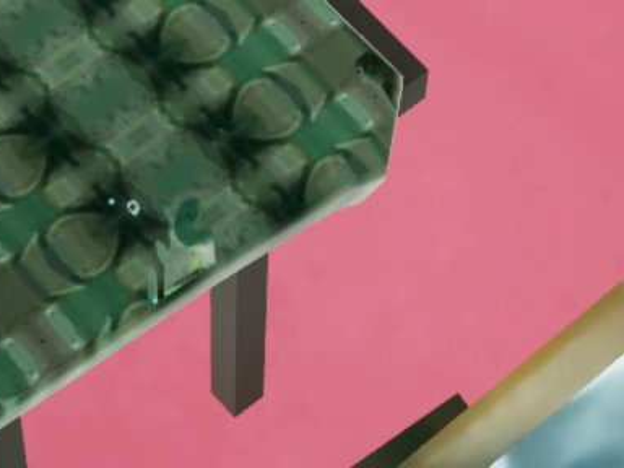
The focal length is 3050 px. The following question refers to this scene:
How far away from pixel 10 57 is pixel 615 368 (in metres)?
0.545

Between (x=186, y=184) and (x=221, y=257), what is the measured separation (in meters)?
0.065

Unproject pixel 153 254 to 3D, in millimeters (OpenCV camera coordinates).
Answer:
(-123, 16, 2380)

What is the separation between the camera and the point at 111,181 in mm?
2405

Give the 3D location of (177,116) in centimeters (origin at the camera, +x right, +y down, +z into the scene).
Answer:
(-10.7, -9.4, 243.3)

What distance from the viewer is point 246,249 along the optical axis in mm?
2410

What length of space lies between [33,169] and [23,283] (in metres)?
0.099

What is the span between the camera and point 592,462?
2.308 m

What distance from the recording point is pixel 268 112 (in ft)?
8.001

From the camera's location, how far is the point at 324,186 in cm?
242.3

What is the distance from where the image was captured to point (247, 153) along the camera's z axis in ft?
7.947

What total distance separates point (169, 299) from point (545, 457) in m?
0.321

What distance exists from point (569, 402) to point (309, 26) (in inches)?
15.22

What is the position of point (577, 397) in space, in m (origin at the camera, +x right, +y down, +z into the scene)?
(0.203, 0.125, 2.333)

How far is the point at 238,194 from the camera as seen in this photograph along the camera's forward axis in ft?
7.895

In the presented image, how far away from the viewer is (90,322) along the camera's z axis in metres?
2.354

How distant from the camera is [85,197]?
239.7 centimetres

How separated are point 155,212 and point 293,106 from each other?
145 millimetres
